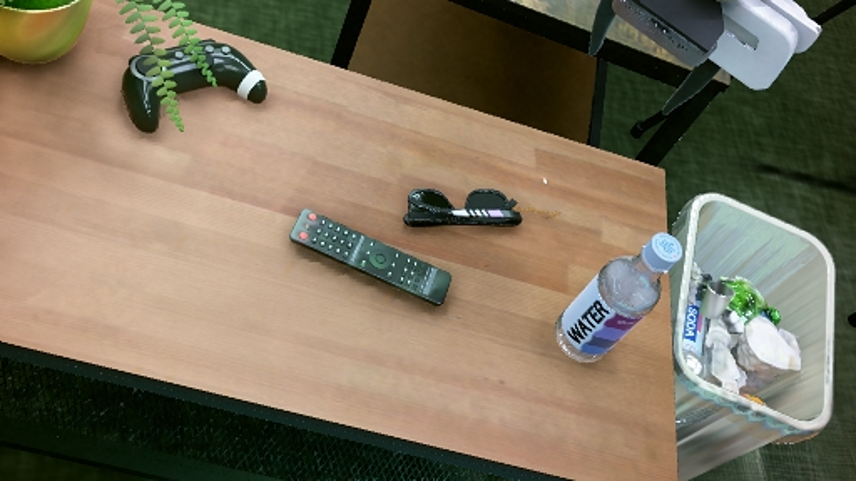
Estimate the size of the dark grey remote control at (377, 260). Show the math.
Real span ≈ 17.8 cm
Edges: (295, 223), (447, 292)
Span in pixels = sqrt((447 - 295)^2 + (292 - 223)^2) = 167 px
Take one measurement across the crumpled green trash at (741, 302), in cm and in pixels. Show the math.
Real span ≈ 5.9 cm
Edges: (739, 317), (746, 279)
Span in pixels = sqrt((746 - 739)^2 + (317 - 279)^2) = 39 px
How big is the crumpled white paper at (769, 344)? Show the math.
Real span ≈ 8.6 cm
Edges: (738, 344), (797, 344)
Span in pixels = 797 - 738 = 59 px
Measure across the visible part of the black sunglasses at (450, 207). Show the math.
Real span ≈ 12.5 cm
Edges: (407, 207), (513, 207)
Span in pixels = 513 - 407 = 106 px
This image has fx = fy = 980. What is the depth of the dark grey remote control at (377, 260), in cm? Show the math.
Depth = focal length * real span / span in pixels = 980 * 17.8 / 167 = 104.5 cm
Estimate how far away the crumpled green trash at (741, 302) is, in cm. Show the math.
Depth = focal length * real span / span in pixels = 980 * 5.9 / 39 = 148.3 cm
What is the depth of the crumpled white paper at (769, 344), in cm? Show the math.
Depth = focal length * real span / span in pixels = 980 * 8.6 / 59 = 142.8 cm
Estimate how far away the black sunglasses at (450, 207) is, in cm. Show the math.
Depth = focal length * real span / span in pixels = 980 * 12.5 / 106 = 115.6 cm
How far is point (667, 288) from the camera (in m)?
1.176
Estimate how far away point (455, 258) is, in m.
1.103
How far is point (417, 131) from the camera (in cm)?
118.6
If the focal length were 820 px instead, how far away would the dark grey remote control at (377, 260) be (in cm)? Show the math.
Depth = focal length * real span / span in pixels = 820 * 17.8 / 167 = 87.4 cm
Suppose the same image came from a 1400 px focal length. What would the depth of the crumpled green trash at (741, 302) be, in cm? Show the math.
Depth = focal length * real span / span in pixels = 1400 * 5.9 / 39 = 211.8 cm
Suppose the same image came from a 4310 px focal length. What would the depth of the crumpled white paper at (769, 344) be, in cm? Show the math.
Depth = focal length * real span / span in pixels = 4310 * 8.6 / 59 = 628.2 cm
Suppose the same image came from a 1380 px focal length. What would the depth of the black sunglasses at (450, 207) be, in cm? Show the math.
Depth = focal length * real span / span in pixels = 1380 * 12.5 / 106 = 162.7 cm
